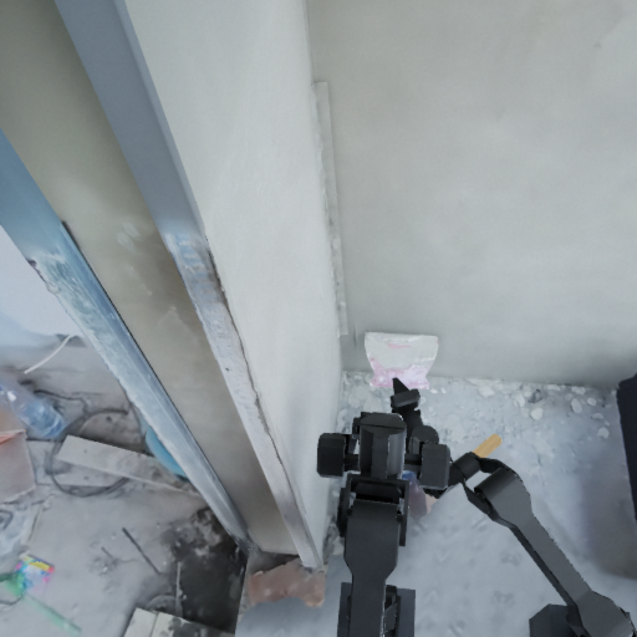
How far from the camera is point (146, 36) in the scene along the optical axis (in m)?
0.354

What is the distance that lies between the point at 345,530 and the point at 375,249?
642 mm

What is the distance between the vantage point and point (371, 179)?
1.076m

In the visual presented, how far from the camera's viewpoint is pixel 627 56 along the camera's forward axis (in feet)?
2.743

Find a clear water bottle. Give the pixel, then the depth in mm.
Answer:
(26,402), 1838 mm

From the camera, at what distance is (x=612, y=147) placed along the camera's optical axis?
96.1 centimetres

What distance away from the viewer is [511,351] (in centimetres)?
147.9

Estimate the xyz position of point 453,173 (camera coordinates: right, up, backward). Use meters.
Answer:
(0.226, 0.243, -1.042)

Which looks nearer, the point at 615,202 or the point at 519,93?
the point at 519,93

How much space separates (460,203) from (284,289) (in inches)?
17.83

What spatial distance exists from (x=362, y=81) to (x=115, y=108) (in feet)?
1.997

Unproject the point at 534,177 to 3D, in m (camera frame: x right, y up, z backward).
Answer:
(0.357, 0.233, -1.028)

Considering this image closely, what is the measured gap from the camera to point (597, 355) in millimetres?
1449

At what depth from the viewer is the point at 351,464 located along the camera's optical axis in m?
0.888

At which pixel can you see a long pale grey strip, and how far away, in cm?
[326, 176], 107.4 cm

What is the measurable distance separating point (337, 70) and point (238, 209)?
1.467 feet

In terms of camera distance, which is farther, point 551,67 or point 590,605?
point 590,605

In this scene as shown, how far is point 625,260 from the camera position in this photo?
3.839ft

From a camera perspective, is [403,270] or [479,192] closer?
[479,192]
